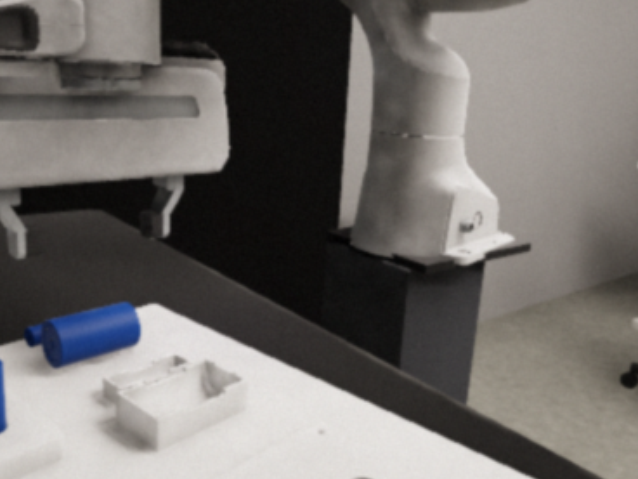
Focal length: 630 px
Depth estimate for the spot at (18,285), please. Approximately 0.581 m
Tell me how far into the scene the spot at (352,351) sits, measured from the camera. Approximately 0.493 m
camera distance: the spot at (97,37) less than the spot at (214,151)? Yep
What's the camera depth reading for the spot at (214,85)? Approximately 0.443 m
Which is closest to the camera between the spot at (193,287) and the large blue cylinder at (59,334)? The large blue cylinder at (59,334)
